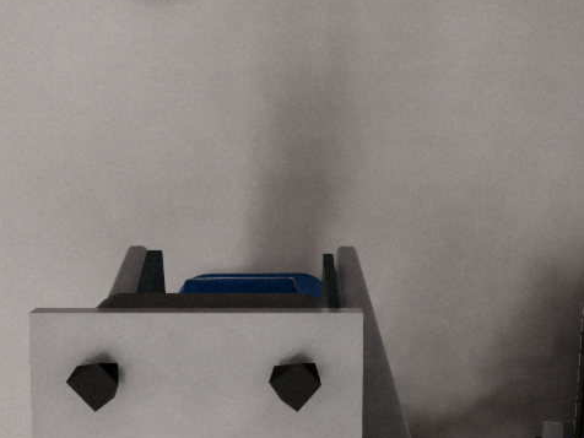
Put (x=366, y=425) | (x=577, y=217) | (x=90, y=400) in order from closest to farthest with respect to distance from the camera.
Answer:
(x=90, y=400) → (x=366, y=425) → (x=577, y=217)

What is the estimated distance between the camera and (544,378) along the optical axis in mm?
287

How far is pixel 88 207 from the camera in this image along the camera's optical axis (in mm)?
263

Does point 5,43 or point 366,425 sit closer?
point 366,425

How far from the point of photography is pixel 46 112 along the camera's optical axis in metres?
0.253

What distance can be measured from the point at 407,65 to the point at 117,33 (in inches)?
3.53

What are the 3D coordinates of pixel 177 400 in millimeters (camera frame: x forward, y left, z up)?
(66, 9, -15)

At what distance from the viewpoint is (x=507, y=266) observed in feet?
0.896

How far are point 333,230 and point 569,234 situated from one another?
0.078m

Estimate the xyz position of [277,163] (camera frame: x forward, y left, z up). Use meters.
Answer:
(0.260, 0.005, 0.018)

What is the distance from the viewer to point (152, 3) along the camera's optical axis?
9.58 inches

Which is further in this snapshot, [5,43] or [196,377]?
[5,43]

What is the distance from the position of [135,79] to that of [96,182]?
3.6 centimetres

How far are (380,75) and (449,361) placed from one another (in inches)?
4.04

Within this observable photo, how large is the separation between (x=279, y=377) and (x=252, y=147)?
7.78 inches

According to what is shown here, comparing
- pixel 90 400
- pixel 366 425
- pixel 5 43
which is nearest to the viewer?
pixel 90 400

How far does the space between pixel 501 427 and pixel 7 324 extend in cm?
17.7

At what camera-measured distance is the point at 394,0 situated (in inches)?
9.66

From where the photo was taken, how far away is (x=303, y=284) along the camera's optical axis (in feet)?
0.875

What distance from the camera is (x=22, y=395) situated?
28.3 centimetres

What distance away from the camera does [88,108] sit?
0.829ft

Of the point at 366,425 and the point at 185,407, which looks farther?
the point at 366,425

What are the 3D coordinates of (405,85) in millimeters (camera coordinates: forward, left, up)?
(253, -35, 42)
